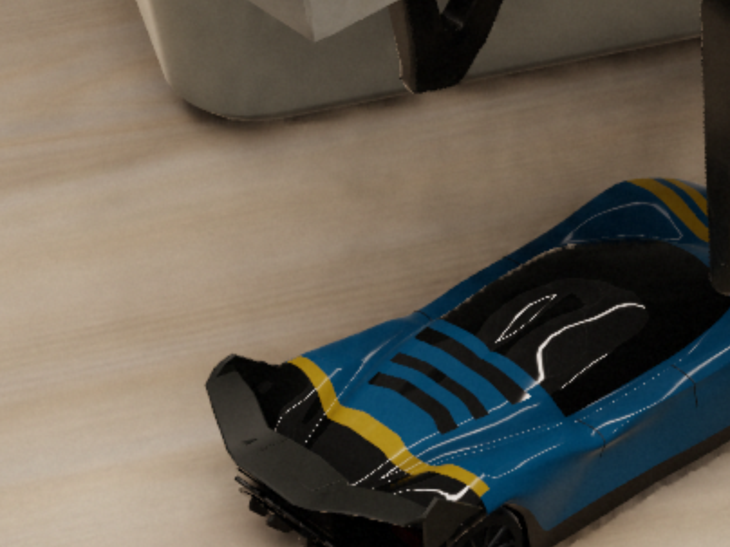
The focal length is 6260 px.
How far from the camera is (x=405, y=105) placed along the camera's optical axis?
4.603 ft

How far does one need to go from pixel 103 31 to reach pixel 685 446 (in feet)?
0.70

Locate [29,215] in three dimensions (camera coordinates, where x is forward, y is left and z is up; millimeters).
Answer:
(1380, 74, 13)

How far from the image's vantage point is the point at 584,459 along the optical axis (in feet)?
4.16

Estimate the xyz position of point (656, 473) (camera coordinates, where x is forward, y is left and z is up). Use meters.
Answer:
(1.287, -0.060, -0.041)

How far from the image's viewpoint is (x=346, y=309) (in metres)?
1.35

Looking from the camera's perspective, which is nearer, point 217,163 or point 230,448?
point 230,448

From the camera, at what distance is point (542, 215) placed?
1.37 metres

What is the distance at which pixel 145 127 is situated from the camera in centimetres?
140.3

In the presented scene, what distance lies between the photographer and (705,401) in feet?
4.22

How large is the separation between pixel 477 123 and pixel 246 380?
133 millimetres

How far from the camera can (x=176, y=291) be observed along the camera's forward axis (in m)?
1.35

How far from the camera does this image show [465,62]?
1307 millimetres

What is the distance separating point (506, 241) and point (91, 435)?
10.7cm

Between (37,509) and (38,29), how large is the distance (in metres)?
0.17
